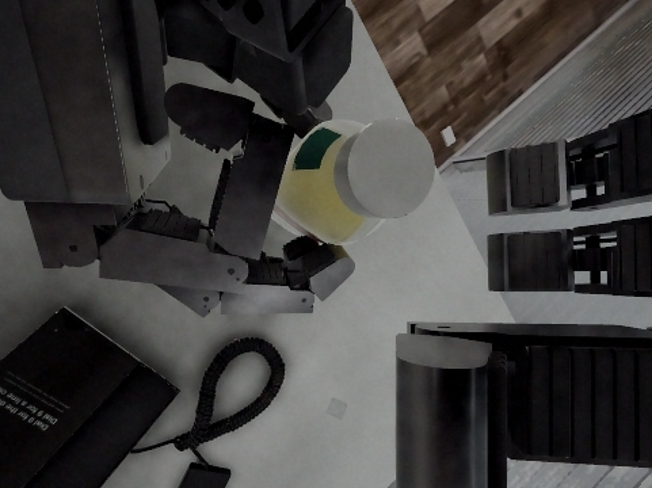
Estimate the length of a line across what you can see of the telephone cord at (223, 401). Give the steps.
True span: about 13.7 cm
Edge pixels: (180, 451), (273, 345)
Apparent span = sqrt((273 - 180)^2 + (451 - 345)^2) = 141 px
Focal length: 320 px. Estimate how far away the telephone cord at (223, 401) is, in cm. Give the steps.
Depth = focal length * true span / apparent span = 320 * 13.7 / 141 = 31.1 cm
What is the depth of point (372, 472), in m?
0.427
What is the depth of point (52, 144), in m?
0.091
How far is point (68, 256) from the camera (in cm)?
11.2
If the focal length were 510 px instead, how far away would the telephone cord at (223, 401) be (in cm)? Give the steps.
Depth = focal length * true span / apparent span = 510 * 13.7 / 141 = 49.6 cm
